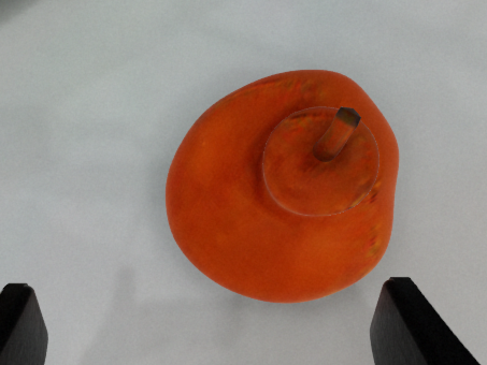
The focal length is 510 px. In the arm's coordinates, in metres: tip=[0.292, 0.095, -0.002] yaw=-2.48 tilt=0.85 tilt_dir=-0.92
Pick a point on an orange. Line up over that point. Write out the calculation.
Orange: at (278, 218)
Spot straight below the gripper: (207, 297)
Offset right in the picture ≈ 0.022 m
Offset up in the picture ≈ 0.026 m
Picture right, in the arm's axes = (cos(yaw), sin(yaw)) = (cos(-2.48), sin(-2.48)) = (-0.789, -0.614)
Picture up, in the arm's axes = (-sin(yaw), cos(yaw)) = (0.614, -0.789)
Move = offset right × picture right + offset up × picture up = 0.022 × (-0.789, -0.614) + 0.026 × (0.614, -0.789) = (-0.001, -0.034) m
Target = tip + move = (0.292, 0.095) + (-0.001, -0.034) = (0.291, 0.061) m
Distance to move = √((-0.001)² + (-0.034)²) = 0.034 m
Already lined up (within 0.02 m)? 0.034 ≥ 0.02, so no
